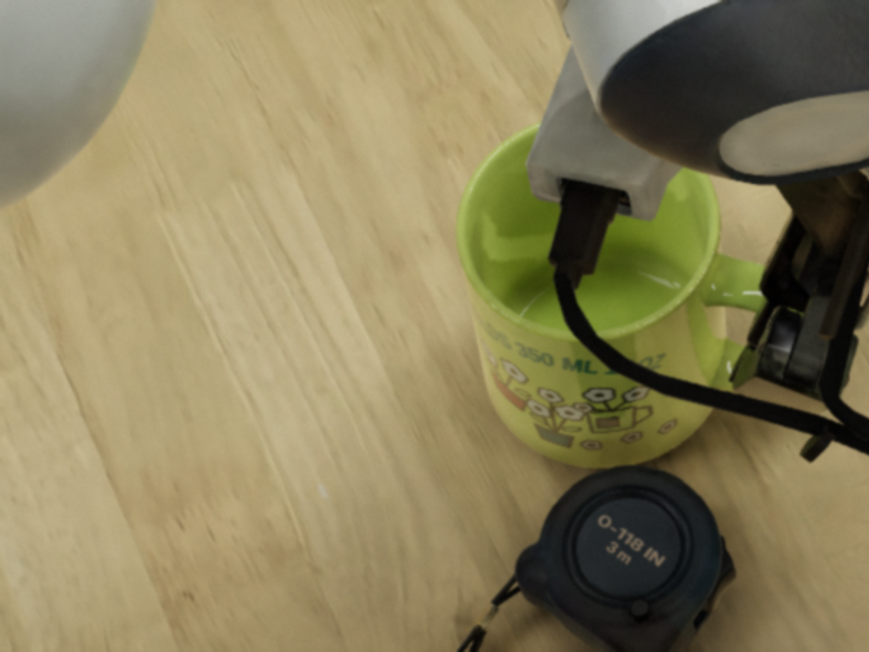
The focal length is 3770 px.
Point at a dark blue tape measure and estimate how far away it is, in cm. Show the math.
Position in the image: (647, 542)
Edges: (535, 542), (687, 646)
Size in pixels = √((687 − 535)² + (646 − 542)²) = 184 px
Real size ≈ 6.1 cm
Distance = focal length × real size ÷ size in pixels = 3770 × 6.1 ÷ 184 = 125.0 cm
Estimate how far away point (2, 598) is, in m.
1.277
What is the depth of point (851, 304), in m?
1.062
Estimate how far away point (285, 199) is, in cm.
134.5
